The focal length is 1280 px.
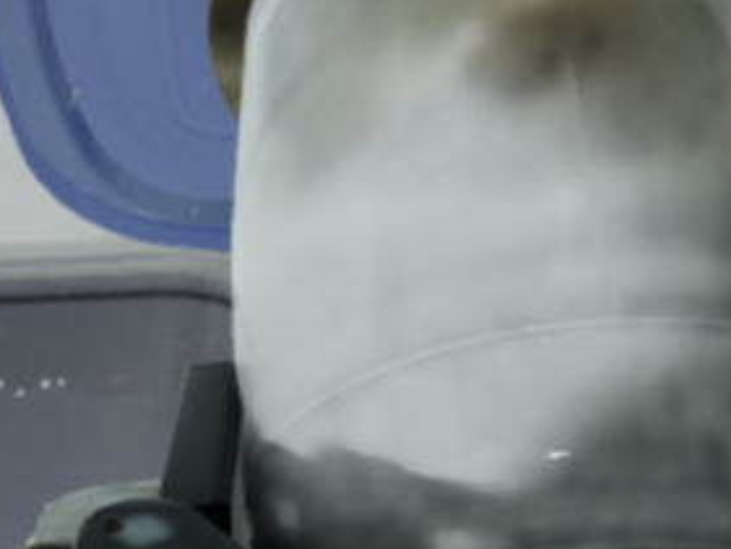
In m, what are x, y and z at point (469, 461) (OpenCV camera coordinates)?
(0.009, 0.017, 0.117)

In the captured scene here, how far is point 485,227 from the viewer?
12.4 cm

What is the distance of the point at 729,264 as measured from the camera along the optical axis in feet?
0.393

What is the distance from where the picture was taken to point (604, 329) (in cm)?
11.6

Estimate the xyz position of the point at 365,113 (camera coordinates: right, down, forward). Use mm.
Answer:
(0, -18, 139)

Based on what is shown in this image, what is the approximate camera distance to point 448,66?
0.446 feet

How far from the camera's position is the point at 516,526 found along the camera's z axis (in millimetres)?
118

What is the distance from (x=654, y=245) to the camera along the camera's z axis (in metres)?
0.120

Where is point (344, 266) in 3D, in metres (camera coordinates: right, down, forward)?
(-0.002, -0.001, 0.131)

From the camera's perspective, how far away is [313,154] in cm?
14.2

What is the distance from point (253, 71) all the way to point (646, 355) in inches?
2.93

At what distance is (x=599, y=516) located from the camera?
117mm

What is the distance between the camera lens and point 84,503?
12.7 cm

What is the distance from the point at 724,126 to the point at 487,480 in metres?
0.044
